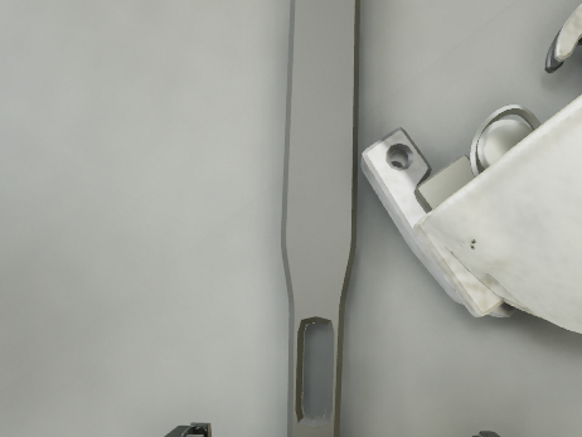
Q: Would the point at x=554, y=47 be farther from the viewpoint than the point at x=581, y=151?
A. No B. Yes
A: B.
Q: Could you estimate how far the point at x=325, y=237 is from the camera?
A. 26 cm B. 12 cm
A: B.
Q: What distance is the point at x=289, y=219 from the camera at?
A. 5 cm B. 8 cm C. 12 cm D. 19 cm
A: C.
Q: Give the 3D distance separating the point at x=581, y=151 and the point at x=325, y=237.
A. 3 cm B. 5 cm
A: B.
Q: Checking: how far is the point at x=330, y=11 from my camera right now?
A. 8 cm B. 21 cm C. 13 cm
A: C.
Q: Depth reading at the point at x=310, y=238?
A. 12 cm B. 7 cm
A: A.
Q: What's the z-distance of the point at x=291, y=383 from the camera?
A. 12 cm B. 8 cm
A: A.
